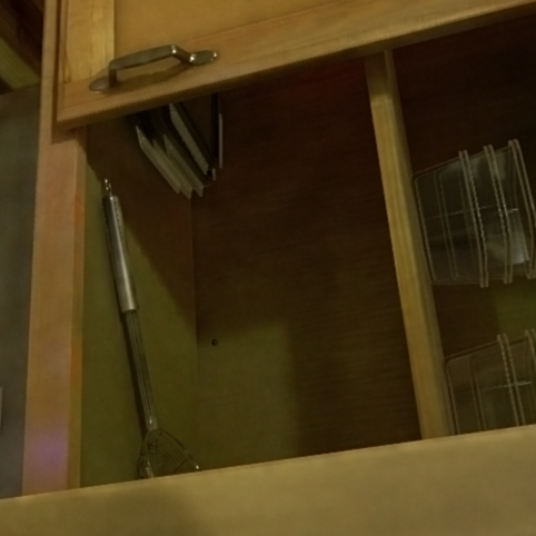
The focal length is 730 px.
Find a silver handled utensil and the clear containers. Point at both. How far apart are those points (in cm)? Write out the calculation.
Silver handled utensil: pixel (115, 212), depth ≈ 72.8 cm
Clear containers: pixel (492, 222), depth ≈ 67.1 cm
Offset in the image plane ≈ 36.3 cm
Depth offset = 72.8 - 67.1 = 5.7 cm
Distance = sqrt(offset in the image plane^2 + depth offset^2) = sqrt(36.3^2 + 5.7^2) = 36.7 cm
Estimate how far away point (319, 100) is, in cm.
101.1
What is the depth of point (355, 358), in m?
0.873
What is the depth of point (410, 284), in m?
0.606
